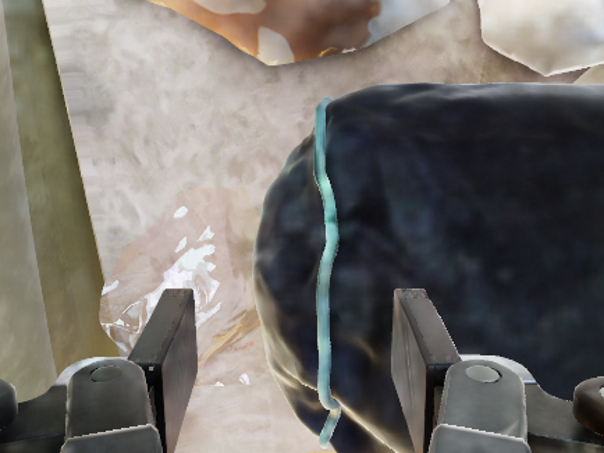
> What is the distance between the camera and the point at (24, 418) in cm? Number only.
9.9
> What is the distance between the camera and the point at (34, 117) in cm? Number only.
47.4
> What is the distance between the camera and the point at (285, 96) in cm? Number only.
34.5
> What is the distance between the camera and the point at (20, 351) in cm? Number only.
33.4
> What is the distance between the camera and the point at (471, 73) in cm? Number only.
34.1
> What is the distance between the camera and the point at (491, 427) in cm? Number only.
8.8
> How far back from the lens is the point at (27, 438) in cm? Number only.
9.4
